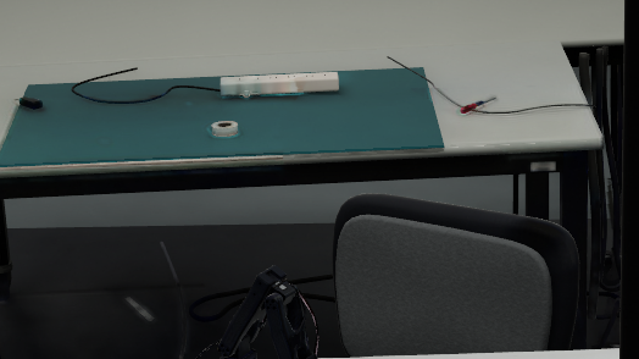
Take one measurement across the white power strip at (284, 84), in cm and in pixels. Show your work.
Real span ≈ 25.8 cm
Opposite edges: (220, 87), (338, 82)
Span in pixels = √((338 − 220)² + (87 − 82)²) = 118 px
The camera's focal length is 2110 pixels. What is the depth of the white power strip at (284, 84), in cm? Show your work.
Depth = focal length × real span / span in pixels = 2110 × 25.8 / 118 = 461.3 cm
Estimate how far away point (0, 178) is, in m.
4.30
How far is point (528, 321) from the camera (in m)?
3.84
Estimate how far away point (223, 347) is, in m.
2.98
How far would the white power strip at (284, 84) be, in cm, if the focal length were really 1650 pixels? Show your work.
Depth = focal length × real span / span in pixels = 1650 × 25.8 / 118 = 360.8 cm
